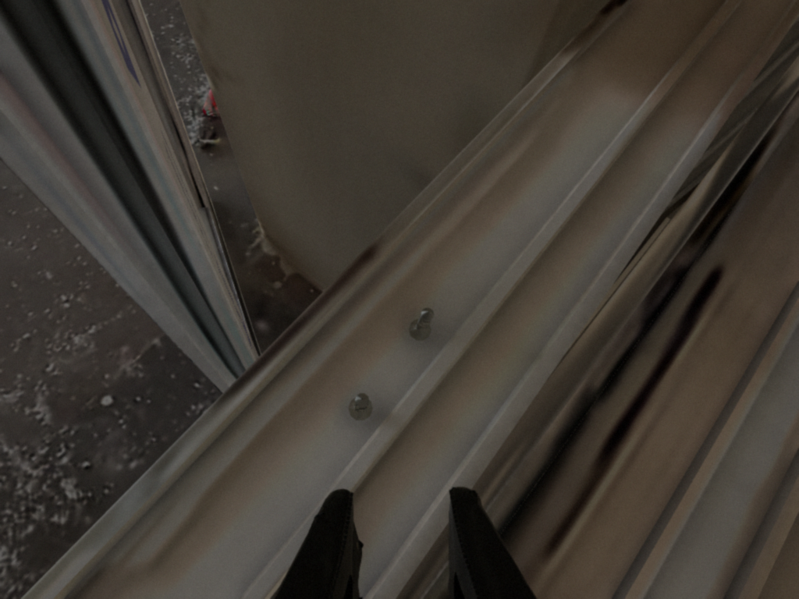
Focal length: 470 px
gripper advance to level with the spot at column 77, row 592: 1 cm
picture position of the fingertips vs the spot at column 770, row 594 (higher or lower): higher
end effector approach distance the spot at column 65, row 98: 7 cm
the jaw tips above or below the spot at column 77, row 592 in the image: above
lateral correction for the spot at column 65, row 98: 9 cm left
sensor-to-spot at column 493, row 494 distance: 14 cm
